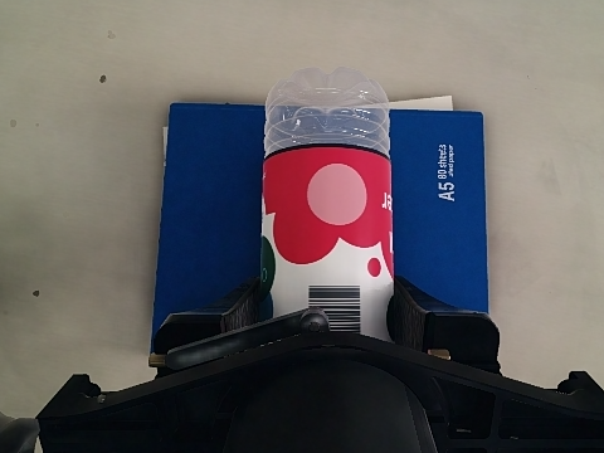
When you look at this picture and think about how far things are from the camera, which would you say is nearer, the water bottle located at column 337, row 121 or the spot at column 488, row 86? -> water bottle located at column 337, row 121
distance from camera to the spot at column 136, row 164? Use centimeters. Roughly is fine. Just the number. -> 26
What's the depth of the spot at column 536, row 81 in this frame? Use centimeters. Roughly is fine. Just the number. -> 26
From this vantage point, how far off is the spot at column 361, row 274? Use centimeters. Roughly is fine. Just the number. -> 17
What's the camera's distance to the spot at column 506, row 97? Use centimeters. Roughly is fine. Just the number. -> 26
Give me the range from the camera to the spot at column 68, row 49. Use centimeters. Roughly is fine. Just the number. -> 27
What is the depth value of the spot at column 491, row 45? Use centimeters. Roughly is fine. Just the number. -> 26
